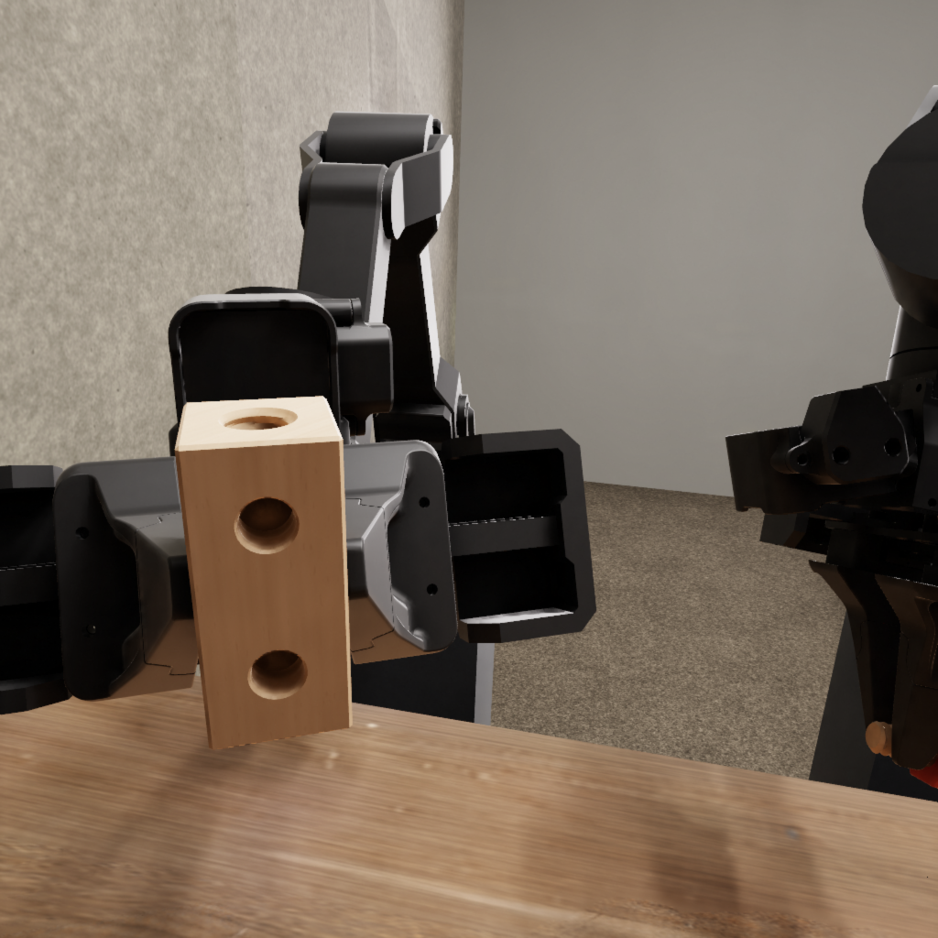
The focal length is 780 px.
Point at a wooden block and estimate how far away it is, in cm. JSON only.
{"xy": [259, 650], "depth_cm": 13.8}
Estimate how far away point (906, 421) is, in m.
0.28
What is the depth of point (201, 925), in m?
0.33
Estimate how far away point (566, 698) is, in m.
1.72
